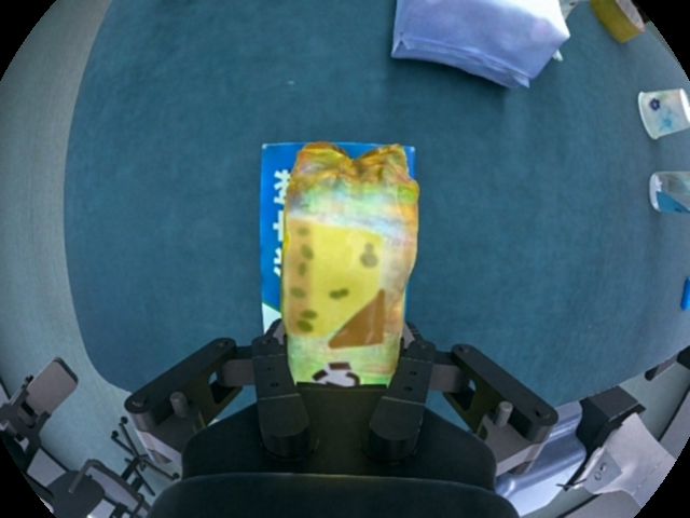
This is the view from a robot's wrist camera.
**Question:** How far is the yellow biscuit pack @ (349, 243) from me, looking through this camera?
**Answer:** The yellow biscuit pack @ (349, 243) has a depth from the camera of 0.108 metres.

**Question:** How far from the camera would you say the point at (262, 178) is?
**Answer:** The point at (262, 178) sits 0.156 metres from the camera.

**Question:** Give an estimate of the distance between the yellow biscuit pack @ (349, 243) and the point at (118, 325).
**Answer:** From the yellow biscuit pack @ (349, 243) to the point at (118, 325) it is 0.308 metres.

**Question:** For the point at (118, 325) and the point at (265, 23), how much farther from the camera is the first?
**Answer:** The offset in depth of the point at (118, 325) relative to the point at (265, 23) is 0.057 metres.

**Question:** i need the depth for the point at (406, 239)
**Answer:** The point at (406, 239) is at a depth of 0.106 metres.

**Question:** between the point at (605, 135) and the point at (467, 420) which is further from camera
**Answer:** Of the point at (605, 135) and the point at (467, 420), the more distant from the viewpoint is the point at (605, 135).

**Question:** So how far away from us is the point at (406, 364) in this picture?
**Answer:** The distance between the camera and the point at (406, 364) comes out to 0.085 metres.

